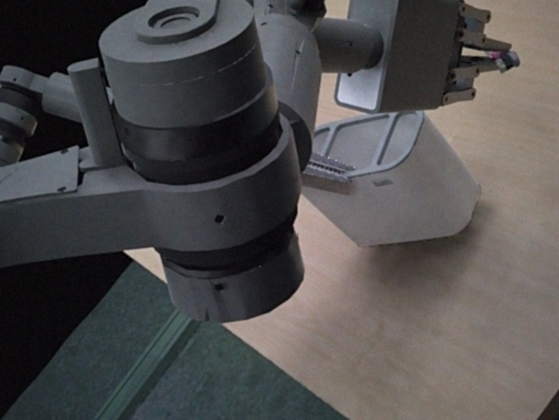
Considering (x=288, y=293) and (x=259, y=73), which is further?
(x=288, y=293)

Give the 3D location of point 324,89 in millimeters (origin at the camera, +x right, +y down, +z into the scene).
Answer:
(59, -156, 1411)

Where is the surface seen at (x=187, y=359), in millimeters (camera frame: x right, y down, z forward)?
(-195, 315, 2291)

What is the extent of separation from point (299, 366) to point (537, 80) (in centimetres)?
39.0

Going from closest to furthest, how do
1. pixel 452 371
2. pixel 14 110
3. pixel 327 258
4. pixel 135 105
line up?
pixel 135 105 → pixel 452 371 → pixel 14 110 → pixel 327 258

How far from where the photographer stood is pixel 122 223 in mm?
431

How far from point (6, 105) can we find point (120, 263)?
1663 mm

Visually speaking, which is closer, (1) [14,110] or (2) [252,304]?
(2) [252,304]

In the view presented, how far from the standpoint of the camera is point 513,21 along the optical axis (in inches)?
48.66

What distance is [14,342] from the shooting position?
101.70 inches

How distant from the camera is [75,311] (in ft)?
8.696

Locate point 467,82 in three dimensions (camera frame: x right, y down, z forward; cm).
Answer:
(16.3, -11.0, 93.8)

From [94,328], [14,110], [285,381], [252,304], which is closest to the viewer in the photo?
[252,304]

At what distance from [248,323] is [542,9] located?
482 mm

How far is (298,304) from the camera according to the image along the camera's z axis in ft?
3.842

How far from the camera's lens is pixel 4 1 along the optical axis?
2.349 meters

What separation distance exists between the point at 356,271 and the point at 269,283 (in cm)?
69.6

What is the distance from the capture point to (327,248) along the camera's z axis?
47.22 inches

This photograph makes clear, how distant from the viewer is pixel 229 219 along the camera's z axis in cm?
42.1

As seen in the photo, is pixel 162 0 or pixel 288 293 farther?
pixel 288 293

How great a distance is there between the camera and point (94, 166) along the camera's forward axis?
437 millimetres

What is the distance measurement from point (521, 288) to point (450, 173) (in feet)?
0.412

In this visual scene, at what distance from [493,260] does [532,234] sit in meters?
0.043
